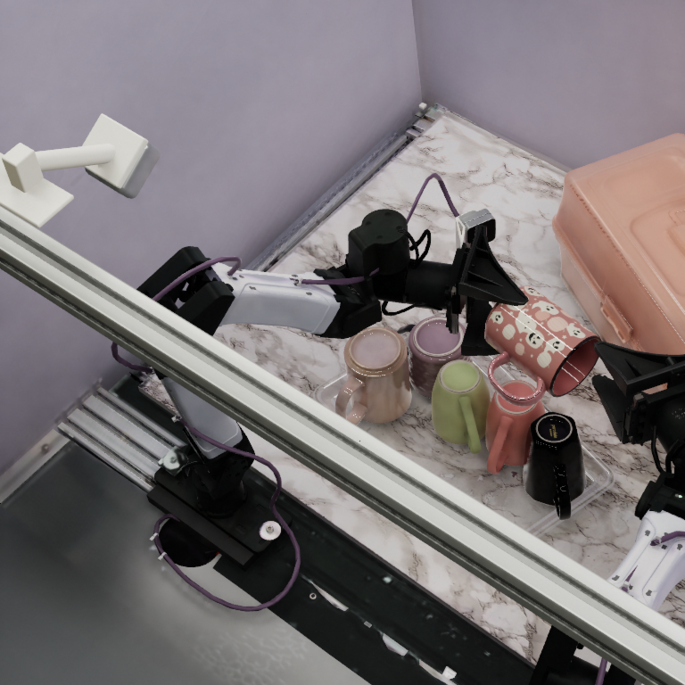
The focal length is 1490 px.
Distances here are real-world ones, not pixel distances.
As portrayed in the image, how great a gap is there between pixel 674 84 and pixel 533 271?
34.4cm

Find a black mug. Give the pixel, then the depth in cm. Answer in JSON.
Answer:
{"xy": [557, 448], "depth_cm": 189.0}

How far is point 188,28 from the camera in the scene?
197.5 cm

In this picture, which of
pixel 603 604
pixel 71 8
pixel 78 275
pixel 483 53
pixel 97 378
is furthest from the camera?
pixel 483 53

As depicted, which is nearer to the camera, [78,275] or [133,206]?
[78,275]

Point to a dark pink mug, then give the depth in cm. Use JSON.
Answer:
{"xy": [556, 341], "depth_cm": 173.4}

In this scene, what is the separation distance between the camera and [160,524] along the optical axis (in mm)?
2011

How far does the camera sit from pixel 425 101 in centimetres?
251.5

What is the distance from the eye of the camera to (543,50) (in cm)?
222.4

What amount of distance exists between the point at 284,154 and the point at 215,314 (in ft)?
2.174

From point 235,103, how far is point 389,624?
768 millimetres

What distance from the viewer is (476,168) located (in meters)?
2.373

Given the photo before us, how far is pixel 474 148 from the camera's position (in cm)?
240.0

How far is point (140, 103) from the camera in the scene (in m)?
1.965

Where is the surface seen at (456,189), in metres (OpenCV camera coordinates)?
(0.179, -0.241, 2.347)

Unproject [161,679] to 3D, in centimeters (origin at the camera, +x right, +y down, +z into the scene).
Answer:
(-22.7, 42.3, 186.8)

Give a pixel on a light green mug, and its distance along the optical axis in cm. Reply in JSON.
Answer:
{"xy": [451, 408], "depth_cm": 198.9}

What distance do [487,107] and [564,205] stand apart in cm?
38.2

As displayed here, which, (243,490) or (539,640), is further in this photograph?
(243,490)

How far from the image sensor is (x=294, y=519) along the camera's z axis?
6.548ft

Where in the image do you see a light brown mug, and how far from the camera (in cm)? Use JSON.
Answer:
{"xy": [377, 369], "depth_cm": 199.3}
